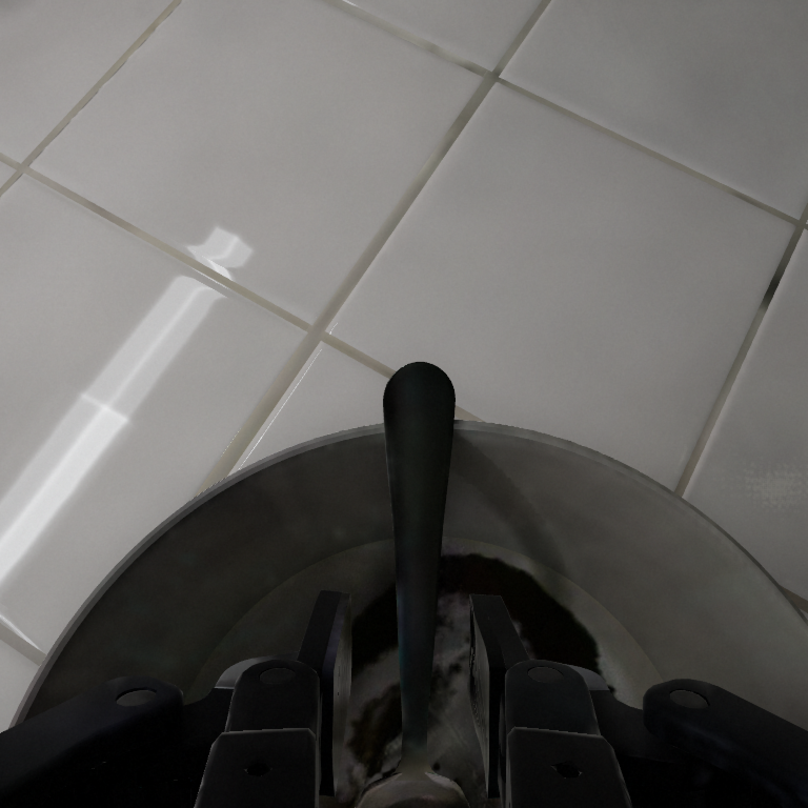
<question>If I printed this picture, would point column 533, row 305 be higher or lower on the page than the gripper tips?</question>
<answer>Higher</answer>
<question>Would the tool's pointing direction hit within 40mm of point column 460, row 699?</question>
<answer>Yes</answer>
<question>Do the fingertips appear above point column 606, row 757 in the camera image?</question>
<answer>Yes</answer>
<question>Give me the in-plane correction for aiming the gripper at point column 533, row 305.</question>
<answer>Right by 38mm, up by 73mm</answer>
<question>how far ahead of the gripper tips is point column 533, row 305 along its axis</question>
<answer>About 71mm</answer>
